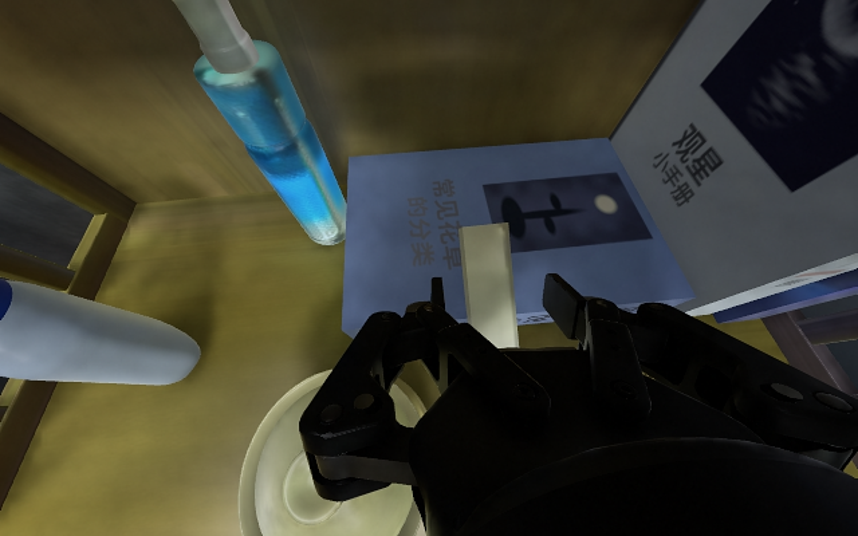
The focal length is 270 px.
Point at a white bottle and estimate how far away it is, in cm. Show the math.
Position in the image: (137, 350)
Edges: (94, 381), (104, 304)
Size in pixels = √((104 - 94)² + (381 - 304)²) = 78 px
True size ≈ 4.8 cm
Distance = focal length · true size / size in pixels = 270 · 4.8 / 78 = 16.6 cm
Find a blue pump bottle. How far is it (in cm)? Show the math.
Position in the image: (302, 177)
Edges: (280, 197), (333, 174)
Size in pixels = √((333 - 280)² + (197 - 174)²) = 58 px
True size ≈ 4.2 cm
Distance = focal length · true size / size in pixels = 270 · 4.2 / 58 = 19.6 cm
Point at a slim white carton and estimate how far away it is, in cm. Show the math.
Position in the image: (492, 255)
Edges: (464, 288), (513, 284)
Size in pixels = √((513 - 464)² + (288 - 284)²) = 49 px
True size ≈ 3.1 cm
Distance = focal length · true size / size in pixels = 270 · 3.1 / 49 = 17.1 cm
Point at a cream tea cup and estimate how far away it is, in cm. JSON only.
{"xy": [250, 529], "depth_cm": 12.7}
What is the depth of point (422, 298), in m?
0.200
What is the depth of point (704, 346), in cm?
9.2
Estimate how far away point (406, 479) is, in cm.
6.9
